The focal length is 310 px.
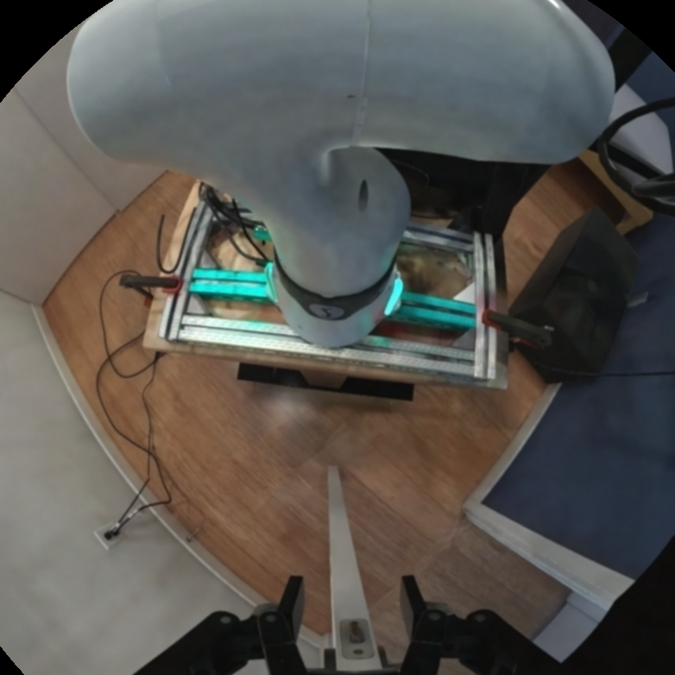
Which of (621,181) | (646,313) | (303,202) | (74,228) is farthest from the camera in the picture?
(74,228)

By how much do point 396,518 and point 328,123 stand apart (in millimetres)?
1243

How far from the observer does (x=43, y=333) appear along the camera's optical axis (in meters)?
1.074

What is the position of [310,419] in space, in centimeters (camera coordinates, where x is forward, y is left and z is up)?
(111.7, 10.4, -30.5)

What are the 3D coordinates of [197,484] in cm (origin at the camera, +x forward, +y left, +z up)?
(103.3, 57.2, -57.1)

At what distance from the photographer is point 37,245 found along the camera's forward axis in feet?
3.177

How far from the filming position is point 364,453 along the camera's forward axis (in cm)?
109.2

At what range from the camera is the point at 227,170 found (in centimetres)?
11.2

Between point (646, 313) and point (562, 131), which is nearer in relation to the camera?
point (562, 131)

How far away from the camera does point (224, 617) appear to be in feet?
0.260

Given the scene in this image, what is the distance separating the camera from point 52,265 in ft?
3.684

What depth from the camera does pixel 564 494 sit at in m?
0.638

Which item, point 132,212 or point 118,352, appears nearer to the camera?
point 118,352

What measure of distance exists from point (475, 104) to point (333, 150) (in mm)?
104

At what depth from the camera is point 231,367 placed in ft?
3.782

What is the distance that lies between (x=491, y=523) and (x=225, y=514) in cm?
100.3

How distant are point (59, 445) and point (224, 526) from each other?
0.728 meters
